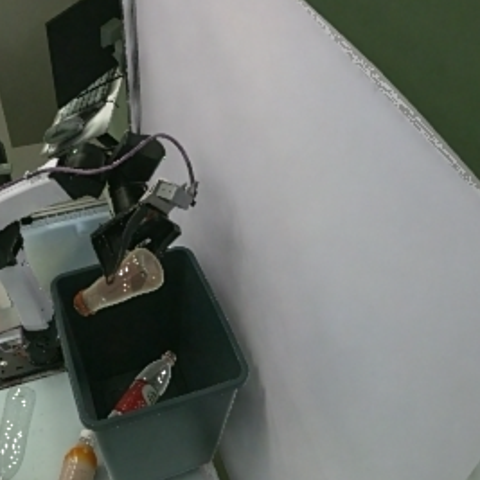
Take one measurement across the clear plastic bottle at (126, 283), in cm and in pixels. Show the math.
Physical span ≈ 15.2 cm
Edges: (84, 316), (158, 259)
Span in pixels = √((158 - 84)² + (316 - 259)²) = 93 px
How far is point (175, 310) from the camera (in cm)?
122.4
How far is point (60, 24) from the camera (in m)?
1.065
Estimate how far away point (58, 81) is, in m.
1.147
